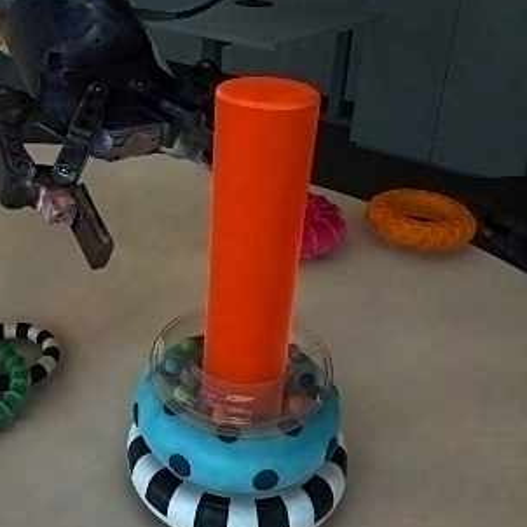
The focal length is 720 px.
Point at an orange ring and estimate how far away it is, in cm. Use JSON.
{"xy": [386, 220], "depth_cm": 58.4}
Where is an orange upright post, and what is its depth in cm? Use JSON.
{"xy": [238, 278], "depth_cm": 29.3}
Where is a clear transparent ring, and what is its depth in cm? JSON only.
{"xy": [311, 363], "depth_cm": 31.7}
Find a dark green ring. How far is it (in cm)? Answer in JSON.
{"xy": [16, 393], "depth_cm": 38.0}
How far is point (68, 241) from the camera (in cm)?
56.9
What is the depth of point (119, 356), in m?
0.437
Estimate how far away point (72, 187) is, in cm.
34.4
